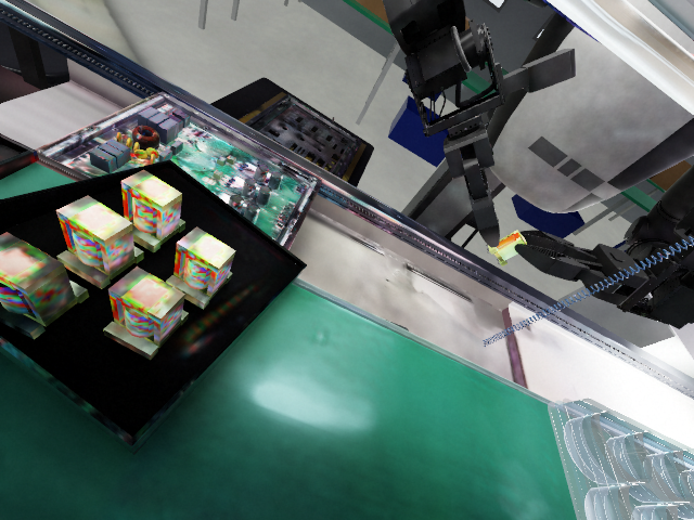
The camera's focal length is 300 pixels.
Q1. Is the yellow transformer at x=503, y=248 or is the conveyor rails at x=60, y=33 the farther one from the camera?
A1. The conveyor rails

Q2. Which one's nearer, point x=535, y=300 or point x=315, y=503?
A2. Point x=315, y=503

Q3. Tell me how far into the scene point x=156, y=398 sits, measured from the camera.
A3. 7.4 inches

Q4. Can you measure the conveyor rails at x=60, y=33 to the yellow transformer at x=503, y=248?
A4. 37.5 inches

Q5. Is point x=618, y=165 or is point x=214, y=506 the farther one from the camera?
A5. Point x=618, y=165

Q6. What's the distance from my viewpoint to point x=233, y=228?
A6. 11.5 inches

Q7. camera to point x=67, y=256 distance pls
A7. 7.9 inches

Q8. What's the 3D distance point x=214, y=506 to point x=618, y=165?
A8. 24.8 inches

